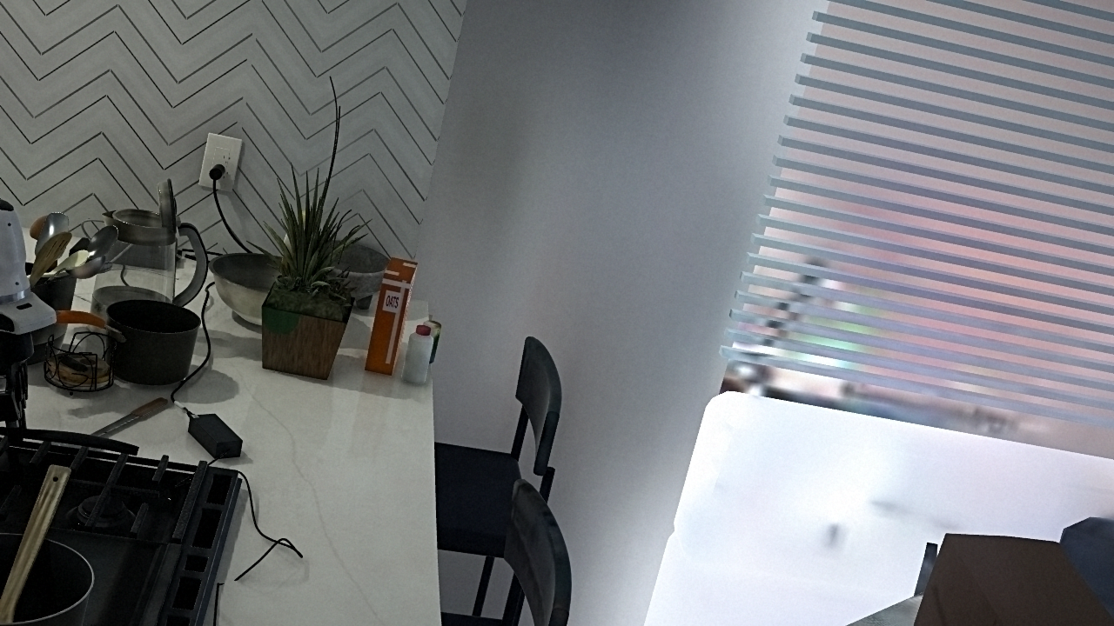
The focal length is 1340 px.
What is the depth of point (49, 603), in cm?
158.7
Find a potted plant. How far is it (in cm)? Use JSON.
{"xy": [303, 326], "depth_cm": 260.5}
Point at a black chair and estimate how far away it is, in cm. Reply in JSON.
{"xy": [529, 540], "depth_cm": 226.3}
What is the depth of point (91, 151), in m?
3.09
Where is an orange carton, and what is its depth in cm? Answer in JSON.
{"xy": [404, 276], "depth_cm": 272.6}
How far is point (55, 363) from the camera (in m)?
2.35
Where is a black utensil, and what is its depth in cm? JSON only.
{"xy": [91, 441], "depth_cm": 198.3}
